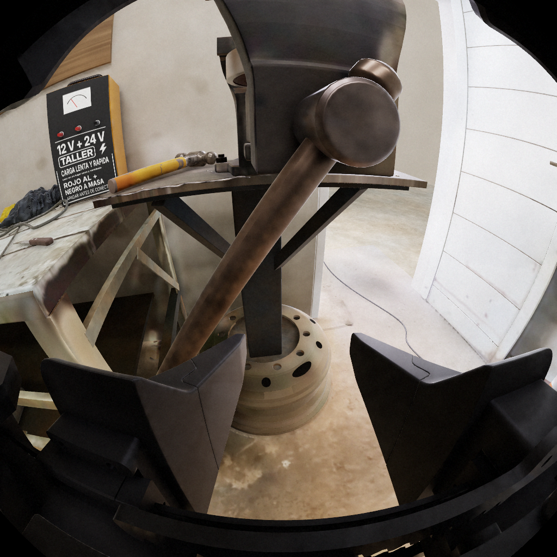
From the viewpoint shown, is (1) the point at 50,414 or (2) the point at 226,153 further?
(2) the point at 226,153

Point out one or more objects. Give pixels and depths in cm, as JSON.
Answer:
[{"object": "yellow handled hammer", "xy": [130, 177], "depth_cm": 30.1}]

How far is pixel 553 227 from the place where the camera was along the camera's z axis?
1.877 ft

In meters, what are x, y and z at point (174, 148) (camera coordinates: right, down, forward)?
(-0.396, -0.498, 0.810)

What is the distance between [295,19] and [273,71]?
0.115ft

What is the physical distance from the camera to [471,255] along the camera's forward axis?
1090 mm

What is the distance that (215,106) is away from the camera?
762 millimetres

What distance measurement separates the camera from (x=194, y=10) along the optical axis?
19.92 inches

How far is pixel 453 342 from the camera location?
1184 millimetres

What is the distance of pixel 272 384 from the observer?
2.496ft

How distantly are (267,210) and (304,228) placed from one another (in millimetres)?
476

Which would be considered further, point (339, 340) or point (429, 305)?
point (429, 305)

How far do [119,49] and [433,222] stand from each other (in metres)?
1.88

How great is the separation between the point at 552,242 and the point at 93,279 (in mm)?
2104

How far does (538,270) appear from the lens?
680mm

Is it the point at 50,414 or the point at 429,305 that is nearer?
the point at 50,414

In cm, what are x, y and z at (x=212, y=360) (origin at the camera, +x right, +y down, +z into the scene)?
(-2.0, 2.5, 7.2)

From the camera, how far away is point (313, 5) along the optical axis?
0.222ft
